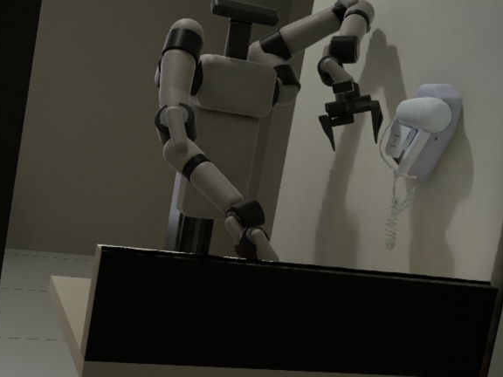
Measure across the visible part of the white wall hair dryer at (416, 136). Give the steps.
True size ≈ 22.1 cm
Endpoints: (397, 174), (444, 83)
Apparent size = √((444 - 397)² + (174 - 83)²) = 102 px
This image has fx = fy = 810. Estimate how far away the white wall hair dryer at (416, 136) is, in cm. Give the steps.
Distance from the camera = focal length × true size / apparent size = 810 × 22.1 / 102 = 175.5 cm
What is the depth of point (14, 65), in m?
1.155
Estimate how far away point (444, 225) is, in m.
1.741
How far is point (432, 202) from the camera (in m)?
1.794
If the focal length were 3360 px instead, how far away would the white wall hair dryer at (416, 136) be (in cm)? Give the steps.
Distance from the camera = focal length × true size / apparent size = 3360 × 22.1 / 102 = 728.0 cm
